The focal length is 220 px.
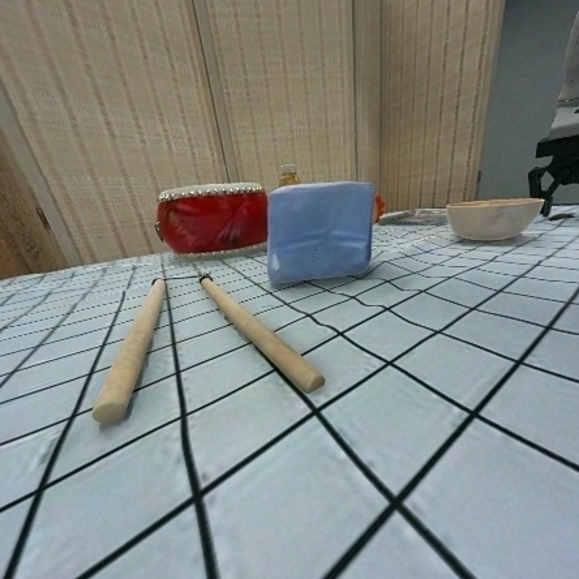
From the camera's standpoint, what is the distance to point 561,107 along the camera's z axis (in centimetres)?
34.8

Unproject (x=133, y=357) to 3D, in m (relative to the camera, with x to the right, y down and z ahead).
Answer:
(-0.090, 0.039, 0.137)

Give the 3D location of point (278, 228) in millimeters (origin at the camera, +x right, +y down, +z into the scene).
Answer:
(-10, -62, 225)

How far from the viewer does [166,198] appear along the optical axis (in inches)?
15.84

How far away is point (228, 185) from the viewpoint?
0.40 m

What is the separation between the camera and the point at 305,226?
22.4cm

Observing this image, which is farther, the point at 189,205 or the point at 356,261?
the point at 189,205

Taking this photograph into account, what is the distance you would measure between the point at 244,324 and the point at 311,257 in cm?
11.2

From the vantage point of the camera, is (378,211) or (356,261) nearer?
(356,261)

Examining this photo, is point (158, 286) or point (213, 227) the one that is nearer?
point (158, 286)

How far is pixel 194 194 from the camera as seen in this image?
38.6cm

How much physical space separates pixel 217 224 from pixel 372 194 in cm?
27.2

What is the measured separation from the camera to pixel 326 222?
22.3cm

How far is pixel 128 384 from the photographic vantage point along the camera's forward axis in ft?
0.39

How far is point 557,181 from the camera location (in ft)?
1.33

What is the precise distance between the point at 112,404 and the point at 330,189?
220 mm

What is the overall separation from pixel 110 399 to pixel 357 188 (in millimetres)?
238
